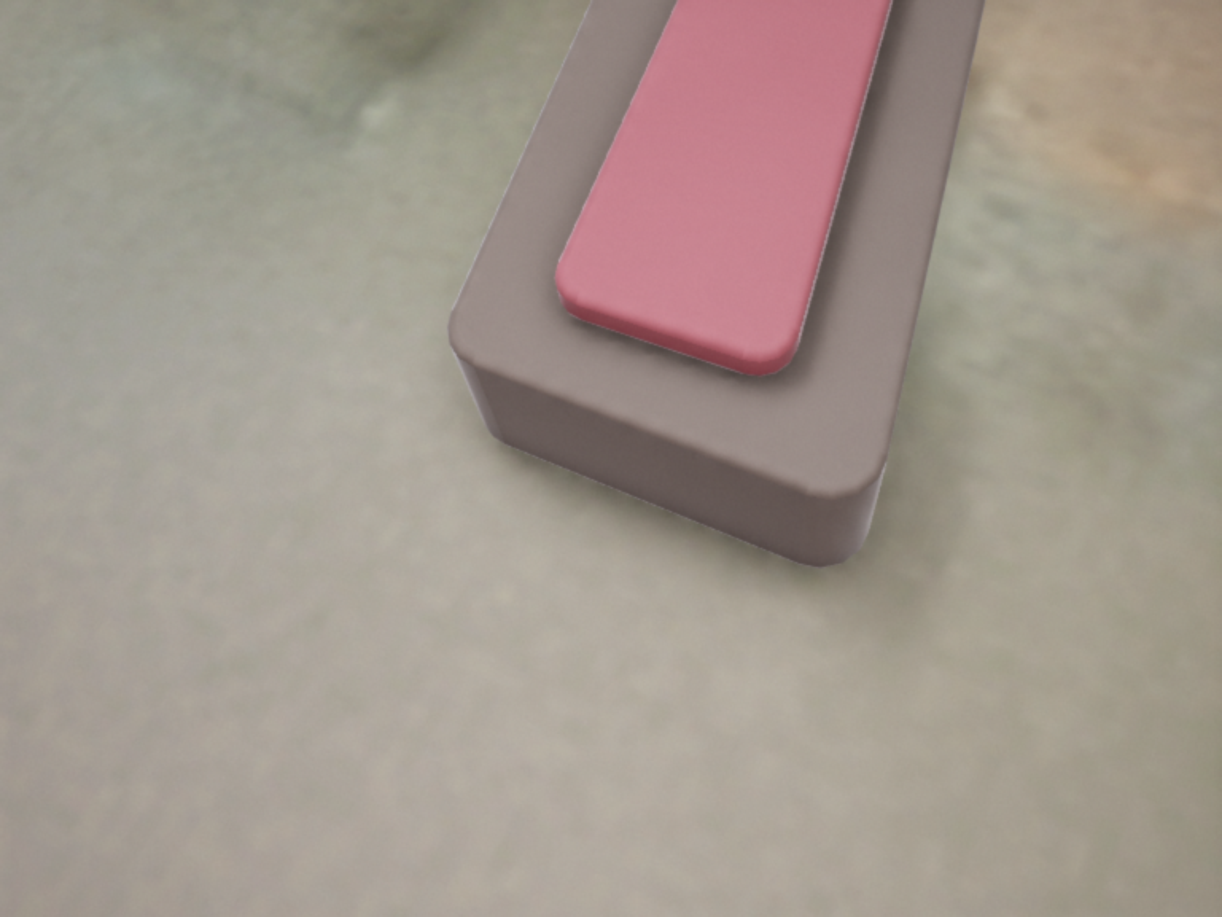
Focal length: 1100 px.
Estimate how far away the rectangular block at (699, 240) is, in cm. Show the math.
Real span ≈ 11.8 cm
Edge pixels: (502, 198), (924, 289)
Apparent span = √((924 - 502)² + (289 - 198)²) = 432 px
Distance from the camera = focal length × real span / apparent span = 1100 × 11.8 / 432 = 30.0 cm
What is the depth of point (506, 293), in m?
0.295
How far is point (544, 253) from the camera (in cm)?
30.0
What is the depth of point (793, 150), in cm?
29.1
